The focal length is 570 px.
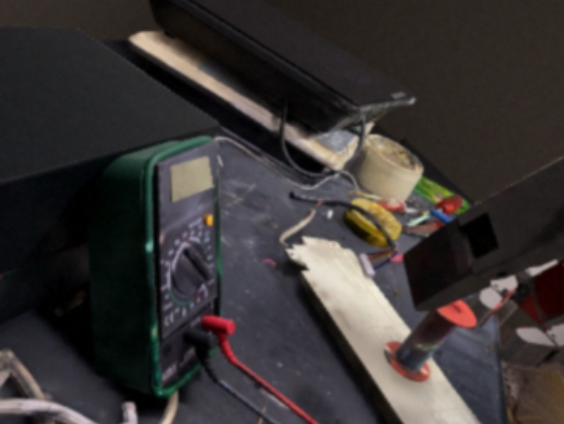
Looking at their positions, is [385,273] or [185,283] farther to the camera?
[385,273]

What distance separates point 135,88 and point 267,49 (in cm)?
35.4

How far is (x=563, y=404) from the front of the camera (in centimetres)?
178.6

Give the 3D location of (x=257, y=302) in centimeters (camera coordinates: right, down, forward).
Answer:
(-2.2, 7.9, 48.9)

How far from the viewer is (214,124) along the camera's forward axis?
0.413 meters

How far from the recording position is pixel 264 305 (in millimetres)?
490

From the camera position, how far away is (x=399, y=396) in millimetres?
435

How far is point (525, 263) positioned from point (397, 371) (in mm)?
203

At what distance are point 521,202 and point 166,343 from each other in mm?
209

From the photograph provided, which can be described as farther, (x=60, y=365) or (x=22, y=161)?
(x=60, y=365)

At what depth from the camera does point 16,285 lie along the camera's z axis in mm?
322

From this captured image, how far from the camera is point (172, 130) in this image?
14.61 inches

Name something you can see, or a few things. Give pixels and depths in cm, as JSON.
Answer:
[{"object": "black induction cooktop", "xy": [288, 74], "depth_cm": 71.7}]

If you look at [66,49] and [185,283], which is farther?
[66,49]

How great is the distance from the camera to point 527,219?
0.923 feet

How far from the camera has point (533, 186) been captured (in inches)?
11.16

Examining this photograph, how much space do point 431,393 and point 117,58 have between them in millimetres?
359

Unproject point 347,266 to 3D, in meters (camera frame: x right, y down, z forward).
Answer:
(0.066, 0.056, 0.577)
